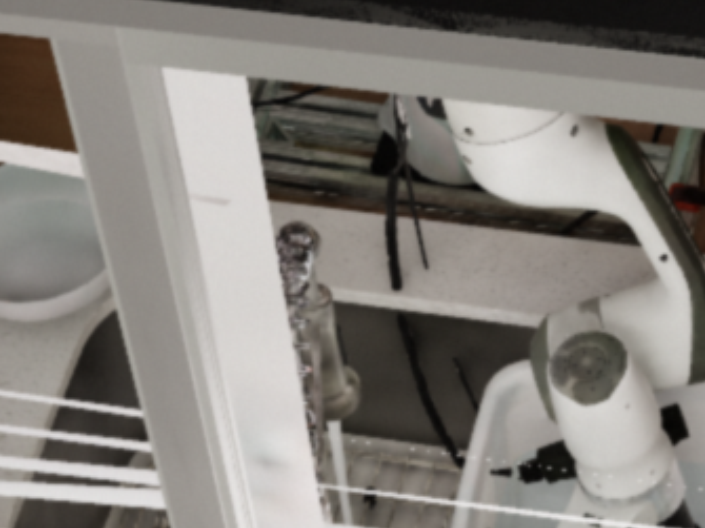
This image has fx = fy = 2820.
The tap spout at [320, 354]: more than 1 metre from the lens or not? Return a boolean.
true
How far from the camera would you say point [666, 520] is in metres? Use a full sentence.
The depth of point [666, 520] is 2.46 metres.
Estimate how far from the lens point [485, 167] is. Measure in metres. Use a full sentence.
Point [485, 167] appears at a camera distance of 2.34 metres.
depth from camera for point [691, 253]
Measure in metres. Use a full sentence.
Point [691, 253] has a depth from the camera of 2.41 metres.
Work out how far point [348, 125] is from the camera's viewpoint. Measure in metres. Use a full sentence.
The distance between the lens and point [348, 125] is 2.97 metres.
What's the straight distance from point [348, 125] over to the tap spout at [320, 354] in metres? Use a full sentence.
The actual distance between point [348, 125] and the tap spout at [320, 354] is close to 0.71 metres.
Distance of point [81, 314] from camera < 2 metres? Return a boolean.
false
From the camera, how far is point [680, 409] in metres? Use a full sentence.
Point [680, 409] sits 2.61 metres from the camera.
